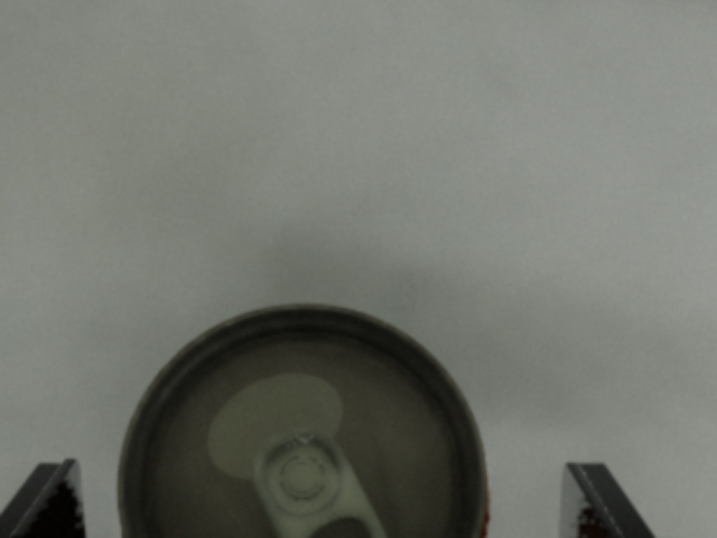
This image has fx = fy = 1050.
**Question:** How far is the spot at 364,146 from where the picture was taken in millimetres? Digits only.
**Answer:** 289

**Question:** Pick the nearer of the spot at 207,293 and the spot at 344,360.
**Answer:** spot at 344,360

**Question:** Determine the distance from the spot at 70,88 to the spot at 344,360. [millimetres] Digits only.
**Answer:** 169

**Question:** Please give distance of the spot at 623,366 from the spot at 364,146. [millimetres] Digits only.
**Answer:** 91

